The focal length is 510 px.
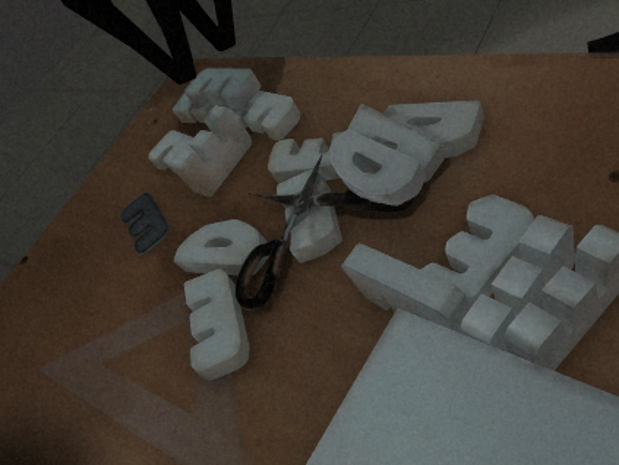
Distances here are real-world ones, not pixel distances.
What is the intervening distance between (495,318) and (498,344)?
1.4 cm

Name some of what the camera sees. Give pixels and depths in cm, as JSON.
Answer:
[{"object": "black scissors", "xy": [346, 199], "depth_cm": 31.8}, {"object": "clear triangle ruler", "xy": [209, 439], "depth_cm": 28.0}]

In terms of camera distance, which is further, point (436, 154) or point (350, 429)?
point (436, 154)

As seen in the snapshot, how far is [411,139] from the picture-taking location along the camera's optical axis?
0.310m

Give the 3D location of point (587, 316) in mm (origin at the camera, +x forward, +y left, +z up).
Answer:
(223, -121, -37)

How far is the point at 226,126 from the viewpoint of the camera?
0.398m

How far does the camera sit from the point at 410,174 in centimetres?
29.0

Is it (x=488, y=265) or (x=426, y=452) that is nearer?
(x=426, y=452)

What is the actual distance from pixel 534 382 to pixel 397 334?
59 mm

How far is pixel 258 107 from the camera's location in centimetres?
42.3

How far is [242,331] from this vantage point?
0.304 meters

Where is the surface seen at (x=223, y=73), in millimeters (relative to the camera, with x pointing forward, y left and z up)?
(450, 75, 138)

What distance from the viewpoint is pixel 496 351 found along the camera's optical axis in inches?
8.06

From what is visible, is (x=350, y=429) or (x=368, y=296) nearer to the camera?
(x=350, y=429)

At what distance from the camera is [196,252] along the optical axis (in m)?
0.353

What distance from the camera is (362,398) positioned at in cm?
21.7

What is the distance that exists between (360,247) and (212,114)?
0.193 metres

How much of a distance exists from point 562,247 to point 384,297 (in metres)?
0.089
